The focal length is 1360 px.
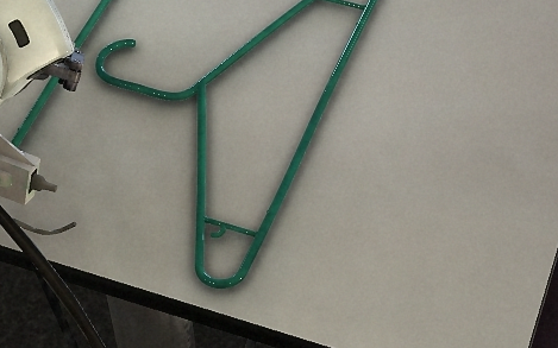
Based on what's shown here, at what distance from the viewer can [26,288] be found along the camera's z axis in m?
2.041

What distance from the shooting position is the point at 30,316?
79.08 inches

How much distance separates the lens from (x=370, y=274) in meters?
1.152

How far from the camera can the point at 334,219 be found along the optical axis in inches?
46.82

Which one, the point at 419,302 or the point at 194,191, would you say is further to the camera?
the point at 194,191

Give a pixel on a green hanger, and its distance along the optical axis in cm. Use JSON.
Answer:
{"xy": [117, 44], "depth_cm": 132.0}

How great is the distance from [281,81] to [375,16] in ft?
0.414

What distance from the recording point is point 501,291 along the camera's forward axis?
1139mm

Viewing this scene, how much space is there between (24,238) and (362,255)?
0.528m

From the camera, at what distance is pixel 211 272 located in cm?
115.6

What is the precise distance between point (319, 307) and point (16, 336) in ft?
3.151

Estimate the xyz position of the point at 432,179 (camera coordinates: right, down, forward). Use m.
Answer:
(0.135, 0.005, 1.214)

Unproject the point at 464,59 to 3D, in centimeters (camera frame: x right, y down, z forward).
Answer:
(17.6, -10.9, 130.5)

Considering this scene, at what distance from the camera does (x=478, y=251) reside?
1165mm

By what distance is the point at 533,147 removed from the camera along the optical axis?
1235 mm

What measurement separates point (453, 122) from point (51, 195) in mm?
372
